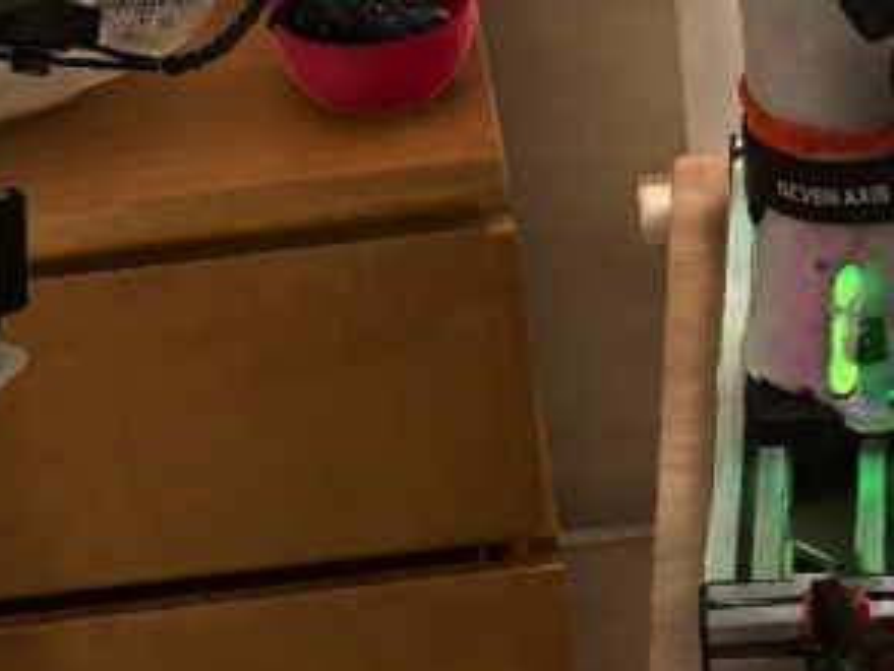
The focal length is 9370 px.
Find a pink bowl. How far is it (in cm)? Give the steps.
Pixel: (398, 68)
Edge pixels: (290, 74), (466, 47)
Size in the image = √((466 - 290)² + (74 - 47)²) = 178 px
Real size ≈ 10.0 cm
Distance from the camera = focal length · real size / size in the image = 9370 · 10.0 / 178 = 526.4 cm
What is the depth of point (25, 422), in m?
5.352
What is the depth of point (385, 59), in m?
5.283
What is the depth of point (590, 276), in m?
5.903
